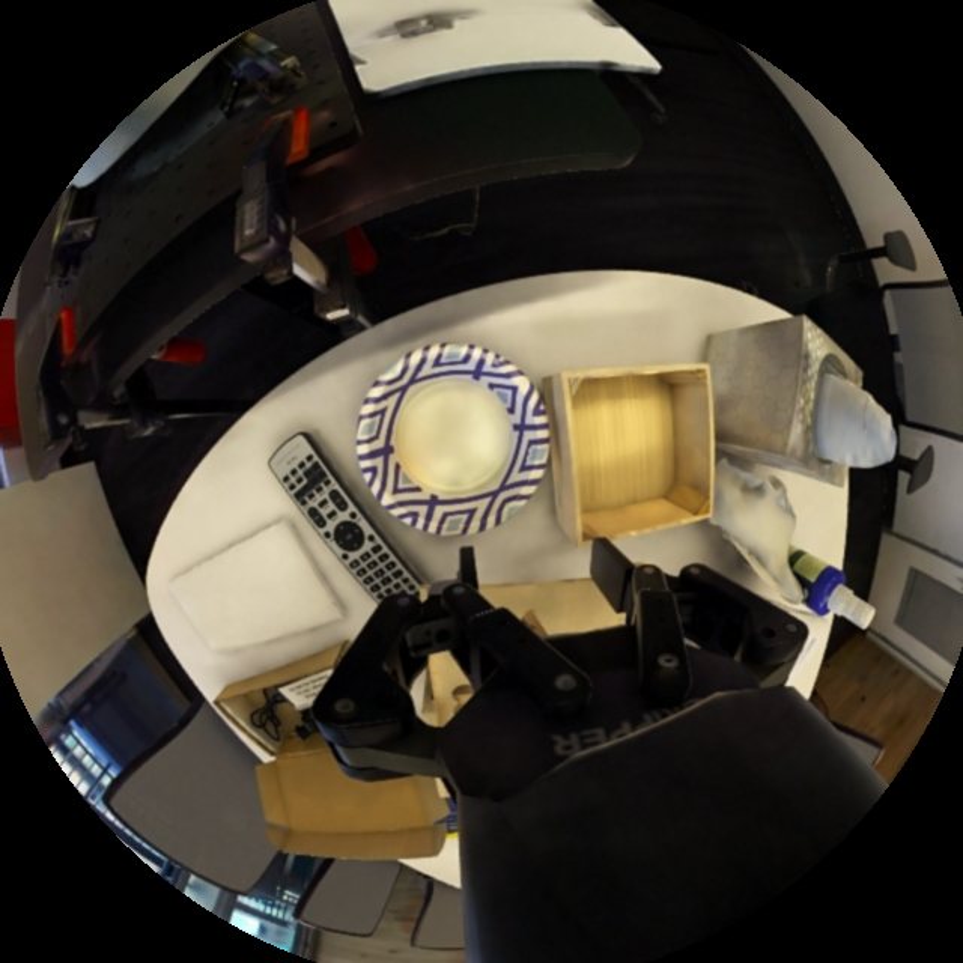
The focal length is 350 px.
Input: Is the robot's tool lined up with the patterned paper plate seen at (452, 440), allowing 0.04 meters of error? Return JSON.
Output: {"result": false}
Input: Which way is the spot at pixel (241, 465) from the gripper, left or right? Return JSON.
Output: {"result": "left"}
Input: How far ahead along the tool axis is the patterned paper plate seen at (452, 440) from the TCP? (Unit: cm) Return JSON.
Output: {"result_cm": 14.3}
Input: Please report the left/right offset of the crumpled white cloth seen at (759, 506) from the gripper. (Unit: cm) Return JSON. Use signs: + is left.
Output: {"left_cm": -24.4}
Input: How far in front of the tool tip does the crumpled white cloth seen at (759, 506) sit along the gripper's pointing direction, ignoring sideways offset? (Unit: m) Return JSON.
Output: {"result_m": 0.076}
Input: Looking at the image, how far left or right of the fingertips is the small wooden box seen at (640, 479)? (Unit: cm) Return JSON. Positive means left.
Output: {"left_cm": -13.7}
